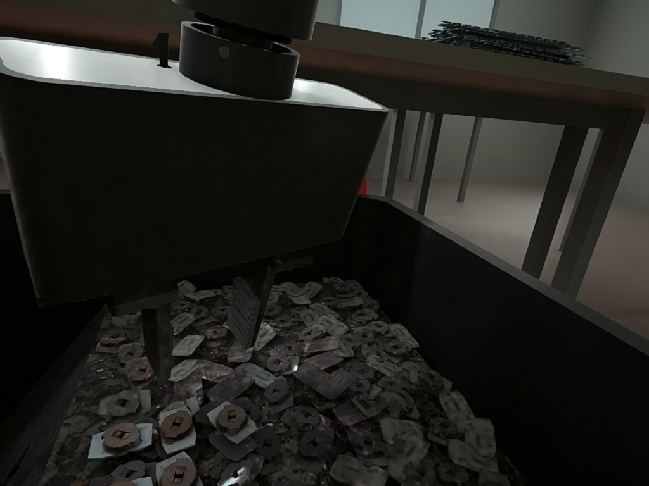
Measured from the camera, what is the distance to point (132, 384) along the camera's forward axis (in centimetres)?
25.8

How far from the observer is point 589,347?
21.1 centimetres

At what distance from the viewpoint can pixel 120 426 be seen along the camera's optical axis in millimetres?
212

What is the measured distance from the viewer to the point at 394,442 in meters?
0.23

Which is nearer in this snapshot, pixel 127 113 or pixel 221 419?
pixel 127 113

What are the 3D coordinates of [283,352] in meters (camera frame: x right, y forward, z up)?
(-0.033, 0.300, -0.088)

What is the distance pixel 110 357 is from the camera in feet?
0.93

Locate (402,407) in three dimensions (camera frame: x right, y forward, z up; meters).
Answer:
(0.053, 0.255, -0.113)

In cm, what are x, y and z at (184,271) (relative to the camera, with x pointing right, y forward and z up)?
(-5.6, 15.0, -1.2)

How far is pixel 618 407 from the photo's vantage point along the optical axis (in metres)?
0.20

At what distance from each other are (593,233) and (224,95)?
91.8 cm

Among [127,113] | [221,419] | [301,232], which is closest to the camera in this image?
[127,113]

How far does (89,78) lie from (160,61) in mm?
39

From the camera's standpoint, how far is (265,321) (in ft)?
1.12

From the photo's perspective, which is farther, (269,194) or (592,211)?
(592,211)

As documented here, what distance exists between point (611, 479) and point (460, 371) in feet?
0.39

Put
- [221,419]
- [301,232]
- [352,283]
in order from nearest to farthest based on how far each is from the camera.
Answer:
[301,232], [221,419], [352,283]

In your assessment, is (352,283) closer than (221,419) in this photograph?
No

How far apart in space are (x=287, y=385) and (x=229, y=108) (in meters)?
0.20

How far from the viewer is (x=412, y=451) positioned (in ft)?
0.73

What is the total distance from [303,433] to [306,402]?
2.6 cm

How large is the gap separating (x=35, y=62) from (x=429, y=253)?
12.38 inches

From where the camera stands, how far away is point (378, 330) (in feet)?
1.12
